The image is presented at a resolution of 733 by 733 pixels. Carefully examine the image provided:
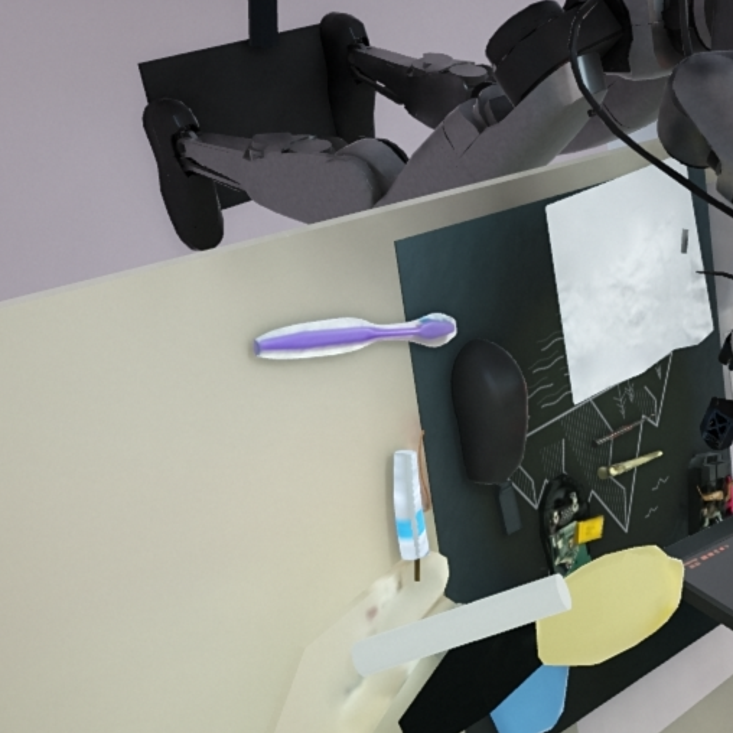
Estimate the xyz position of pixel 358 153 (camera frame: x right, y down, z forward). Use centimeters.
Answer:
(-0.9, -24.1, 149.1)

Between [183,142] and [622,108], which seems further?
[183,142]

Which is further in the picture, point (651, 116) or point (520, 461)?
point (651, 116)

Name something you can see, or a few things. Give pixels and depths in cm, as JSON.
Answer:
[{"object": "black computer mouse", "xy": [491, 458], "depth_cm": 107.5}, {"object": "exposed electronics", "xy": [563, 514], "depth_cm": 116.7}, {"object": "white sheet", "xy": [605, 331], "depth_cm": 119.5}, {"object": "purple toothbrush", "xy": [305, 336], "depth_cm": 96.4}]

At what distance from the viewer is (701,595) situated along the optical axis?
100.4cm

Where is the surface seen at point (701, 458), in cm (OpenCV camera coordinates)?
(33.5, 9.1, 129.0)

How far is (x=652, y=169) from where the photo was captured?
1222 mm

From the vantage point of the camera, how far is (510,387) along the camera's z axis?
106.5cm

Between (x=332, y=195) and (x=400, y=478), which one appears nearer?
(x=400, y=478)

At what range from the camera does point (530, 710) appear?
1138 millimetres

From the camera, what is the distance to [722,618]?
99.0 centimetres

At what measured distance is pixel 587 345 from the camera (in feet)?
3.875

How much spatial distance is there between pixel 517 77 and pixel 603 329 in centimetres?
26.3

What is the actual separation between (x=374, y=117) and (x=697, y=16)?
2.580ft

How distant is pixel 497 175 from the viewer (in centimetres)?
132.9

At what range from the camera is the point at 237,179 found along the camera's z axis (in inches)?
64.59

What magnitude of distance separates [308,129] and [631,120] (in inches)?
22.10

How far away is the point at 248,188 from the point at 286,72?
305 millimetres
